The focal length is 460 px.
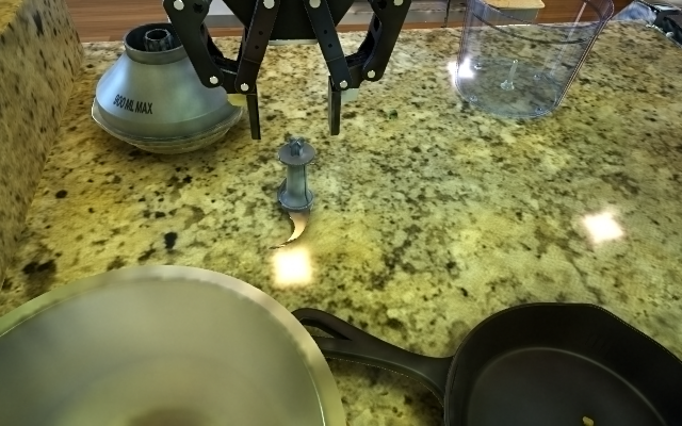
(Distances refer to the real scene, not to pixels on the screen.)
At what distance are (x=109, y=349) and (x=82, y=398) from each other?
22 millimetres

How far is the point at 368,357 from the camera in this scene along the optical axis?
26.5cm

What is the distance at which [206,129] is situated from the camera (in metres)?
0.401

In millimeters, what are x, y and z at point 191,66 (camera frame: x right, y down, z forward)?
(-127, -124, 393)

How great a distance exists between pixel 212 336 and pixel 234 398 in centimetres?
2.9

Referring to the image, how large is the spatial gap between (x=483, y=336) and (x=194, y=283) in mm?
185

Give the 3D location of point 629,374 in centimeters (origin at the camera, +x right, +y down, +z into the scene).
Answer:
(18.0, 10.1, 29.0)

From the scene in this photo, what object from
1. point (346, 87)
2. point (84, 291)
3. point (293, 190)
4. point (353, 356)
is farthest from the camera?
point (293, 190)

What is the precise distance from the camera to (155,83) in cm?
38.1

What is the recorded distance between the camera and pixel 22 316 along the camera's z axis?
16.4 cm

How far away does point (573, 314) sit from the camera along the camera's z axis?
0.971 ft

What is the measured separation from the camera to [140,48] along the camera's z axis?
1.347 feet

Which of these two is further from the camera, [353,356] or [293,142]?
[293,142]

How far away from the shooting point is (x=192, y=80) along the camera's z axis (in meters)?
0.392

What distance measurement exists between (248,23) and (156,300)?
167 mm

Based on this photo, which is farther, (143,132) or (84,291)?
(143,132)

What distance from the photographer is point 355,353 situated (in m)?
0.266
